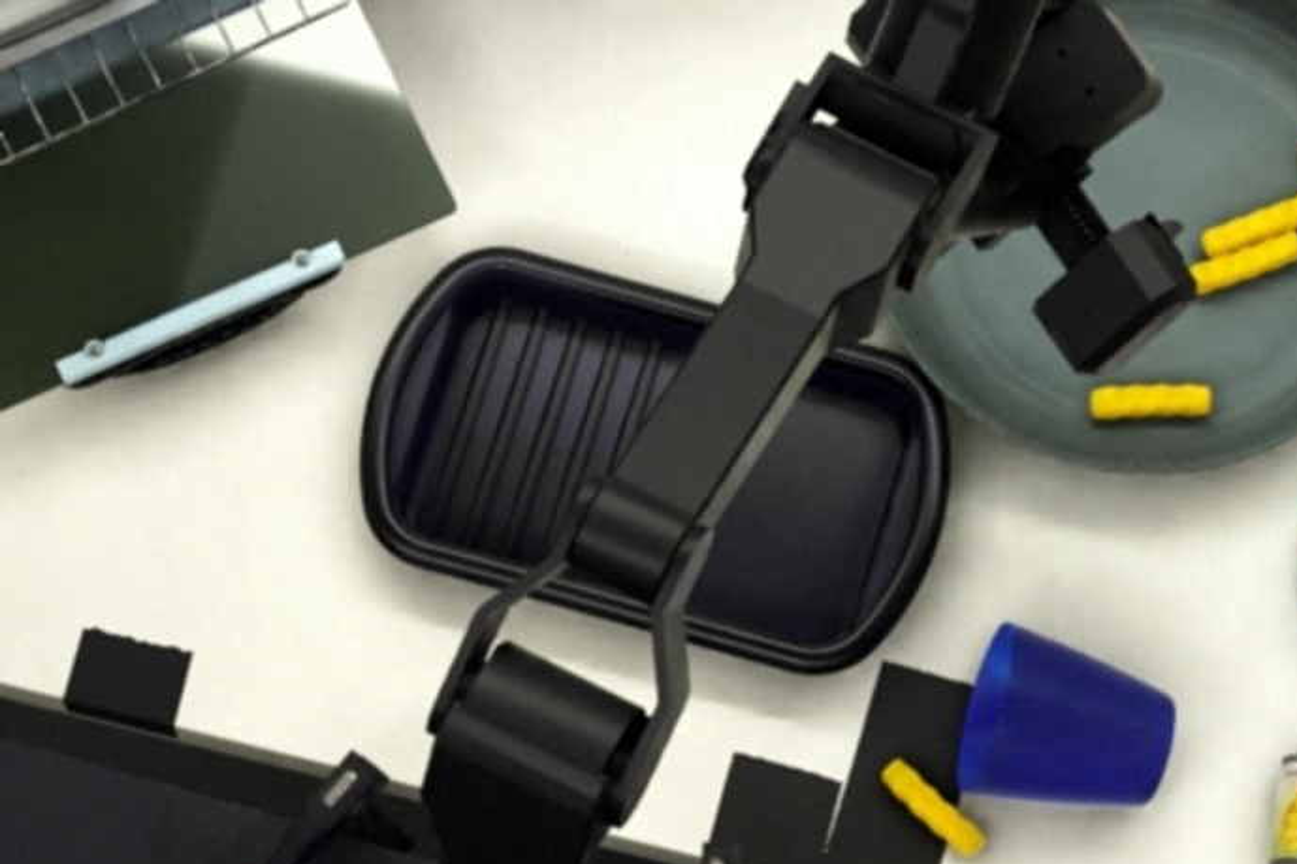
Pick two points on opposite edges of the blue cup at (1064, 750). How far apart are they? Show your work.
True span: about 6.6 cm
Edges: (1051, 803), (1088, 655)
Apparent span = sqrt((1088 - 1051)^2 + (803 - 655)^2) = 153 px
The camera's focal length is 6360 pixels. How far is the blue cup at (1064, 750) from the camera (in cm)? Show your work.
Distance = focal length * true span / apparent span = 6360 * 6.6 / 153 = 274.4 cm
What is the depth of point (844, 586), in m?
2.811
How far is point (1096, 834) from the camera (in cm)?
278.6
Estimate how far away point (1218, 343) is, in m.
2.843
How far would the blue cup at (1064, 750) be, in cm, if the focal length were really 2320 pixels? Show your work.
Distance = focal length * true span / apparent span = 2320 * 6.6 / 153 = 100.1 cm
